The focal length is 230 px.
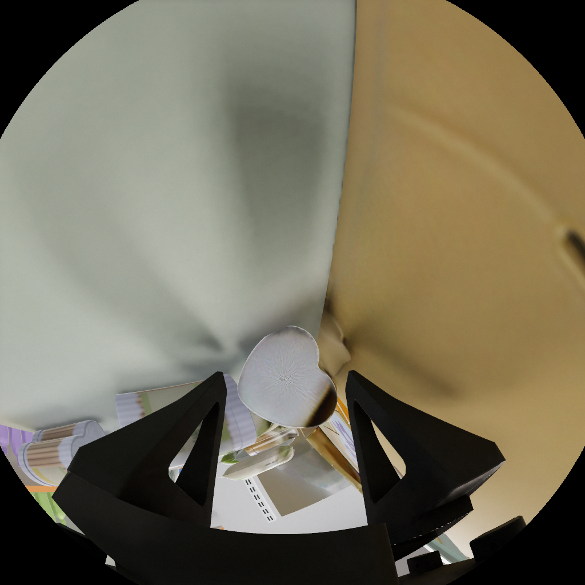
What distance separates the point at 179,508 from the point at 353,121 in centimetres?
11.5

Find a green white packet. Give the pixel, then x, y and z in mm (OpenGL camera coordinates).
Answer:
(277, 456), at (-21, -223, -254)

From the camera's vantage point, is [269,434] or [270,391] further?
[269,434]

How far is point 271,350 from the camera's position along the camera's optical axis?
0.114 metres

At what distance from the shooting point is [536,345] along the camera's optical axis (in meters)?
0.025

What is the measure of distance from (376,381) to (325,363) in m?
0.078

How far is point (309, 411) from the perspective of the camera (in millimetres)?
97

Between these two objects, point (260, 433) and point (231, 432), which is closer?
point (231, 432)

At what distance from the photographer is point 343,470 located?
0.463 metres

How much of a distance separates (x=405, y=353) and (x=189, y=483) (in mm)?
98

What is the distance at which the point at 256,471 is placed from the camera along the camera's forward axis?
0.244 m

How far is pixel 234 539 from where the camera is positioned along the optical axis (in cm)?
2.0

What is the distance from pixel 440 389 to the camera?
60mm

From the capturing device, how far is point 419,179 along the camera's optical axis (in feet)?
0.121

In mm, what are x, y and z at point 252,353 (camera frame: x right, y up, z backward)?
(-20, -31, -113)

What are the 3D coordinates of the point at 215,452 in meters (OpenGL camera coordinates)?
(-0.033, -0.069, -0.077)

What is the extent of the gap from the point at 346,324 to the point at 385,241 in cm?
5.7

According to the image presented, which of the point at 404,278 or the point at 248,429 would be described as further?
the point at 248,429
